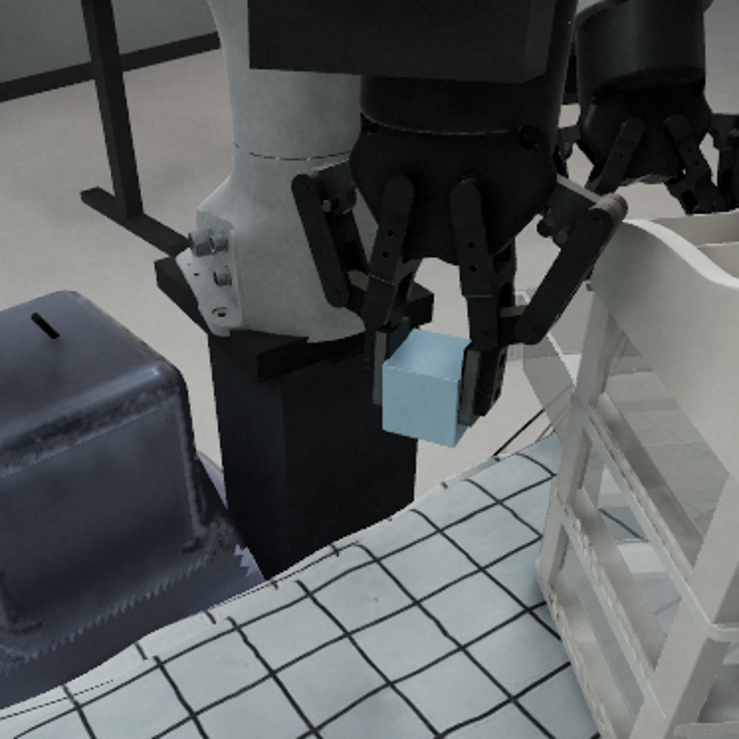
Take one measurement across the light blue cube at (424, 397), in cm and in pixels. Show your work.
True size ≈ 5.0 cm
Endpoints: (423, 439), (427, 331)
Size in the image = √((427 − 423)² + (439 − 331)²) = 108 px
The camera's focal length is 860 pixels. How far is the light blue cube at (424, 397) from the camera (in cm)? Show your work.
Depth = focal length × true size ÷ size in the image = 860 × 5.0 ÷ 108 = 39.8 cm
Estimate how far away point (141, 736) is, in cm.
43.3
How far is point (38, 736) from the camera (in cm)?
43.4
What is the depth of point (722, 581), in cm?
29.5
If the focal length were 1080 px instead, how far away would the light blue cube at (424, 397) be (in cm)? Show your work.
Depth = focal length × true size ÷ size in the image = 1080 × 5.0 ÷ 108 = 50.0 cm
